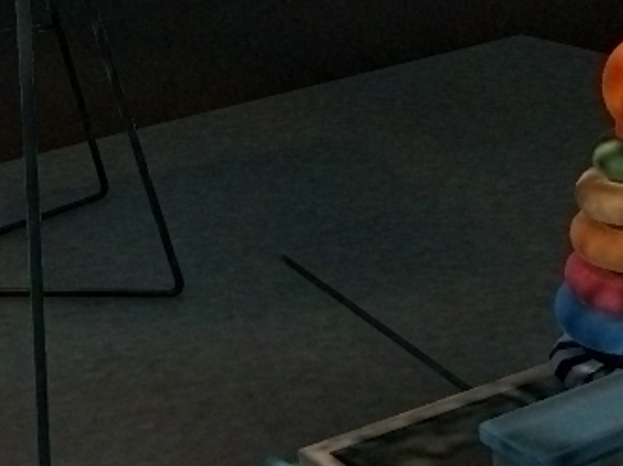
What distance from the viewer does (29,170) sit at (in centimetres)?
113.2

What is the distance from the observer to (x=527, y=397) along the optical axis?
3.059 ft

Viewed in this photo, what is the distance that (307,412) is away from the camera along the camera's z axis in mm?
1830

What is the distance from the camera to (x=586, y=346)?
893 millimetres

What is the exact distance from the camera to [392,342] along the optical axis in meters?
1.985

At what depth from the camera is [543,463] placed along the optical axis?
0.686 metres
